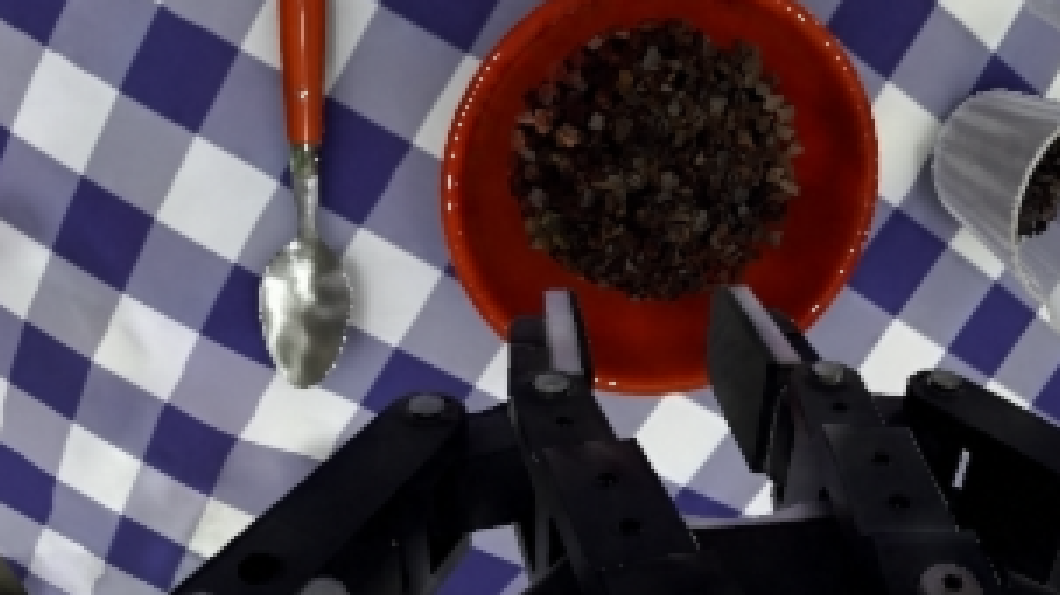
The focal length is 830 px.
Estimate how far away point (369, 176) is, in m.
0.345
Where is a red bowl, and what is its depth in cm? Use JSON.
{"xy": [659, 344], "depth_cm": 33.1}
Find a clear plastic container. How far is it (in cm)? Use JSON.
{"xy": [981, 183], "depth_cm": 29.8}
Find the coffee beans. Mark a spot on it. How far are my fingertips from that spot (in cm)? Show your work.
Where the fingertips would meet: pixel (642, 331), depth: about 16.7 cm
Coffee beans: pixel (547, 166), depth: about 33.3 cm
Forward = object depth - fingertip depth = 33.3 - 16.7 = 16.6 cm
Right of the fingertips: about -1.3 cm
Down from the fingertips: about -3.6 cm
Total distance = sqrt(forward^2 + right^2 + down^2) = sqrt(16.6^2 + (-1.3)^2 + (-3.6)^2) = 17.0 cm
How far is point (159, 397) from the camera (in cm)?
37.1
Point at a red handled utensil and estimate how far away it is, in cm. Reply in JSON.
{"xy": [316, 299], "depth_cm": 35.3}
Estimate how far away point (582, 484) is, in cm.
9.0
